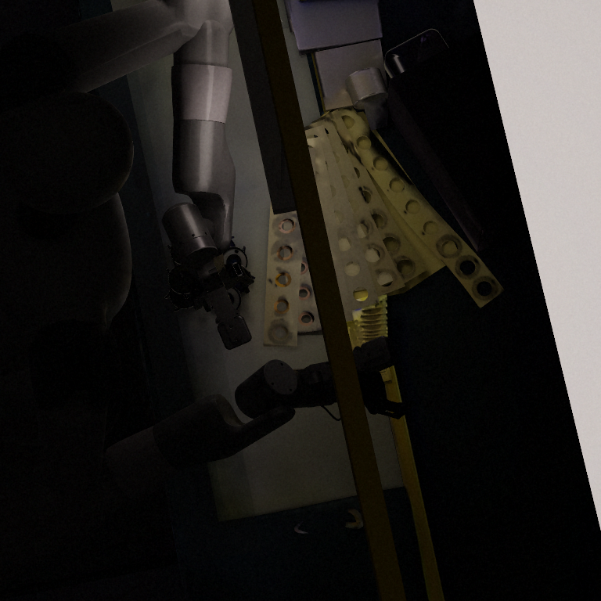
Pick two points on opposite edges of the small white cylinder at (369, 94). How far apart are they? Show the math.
Real size ≈ 10.1 cm
Edge pixels: (360, 69), (381, 127)
Size in the image = sqrt((381 - 360)^2 + (127 - 69)^2) = 62 px
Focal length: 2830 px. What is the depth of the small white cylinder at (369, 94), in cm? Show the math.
Distance = focal length * real size / size in the image = 2830 * 10.1 / 62 = 461.0 cm
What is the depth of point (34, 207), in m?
3.794
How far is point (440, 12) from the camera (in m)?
4.664
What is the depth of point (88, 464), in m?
4.048
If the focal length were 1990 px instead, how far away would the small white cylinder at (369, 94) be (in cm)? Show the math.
Distance = focal length * real size / size in the image = 1990 * 10.1 / 62 = 324.2 cm
